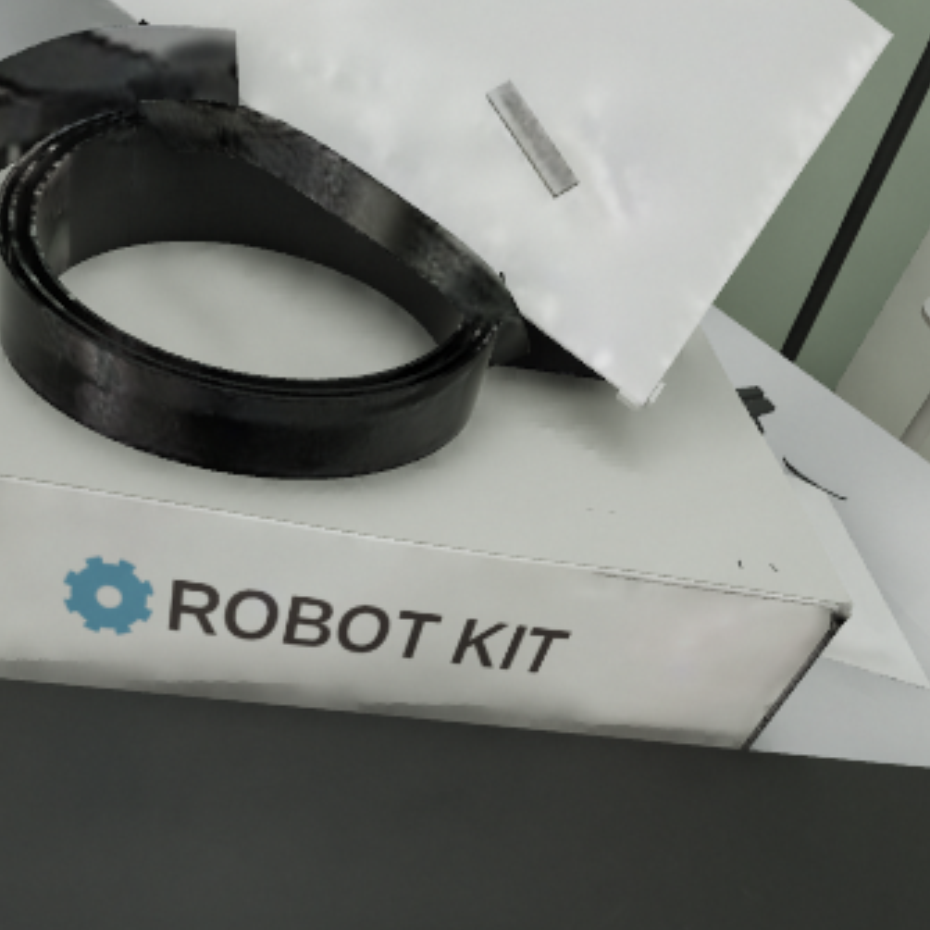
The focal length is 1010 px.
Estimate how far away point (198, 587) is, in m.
0.388
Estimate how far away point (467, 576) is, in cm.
39.8
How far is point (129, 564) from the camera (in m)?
0.377
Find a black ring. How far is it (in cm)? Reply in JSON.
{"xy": [106, 117], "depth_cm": 44.3}
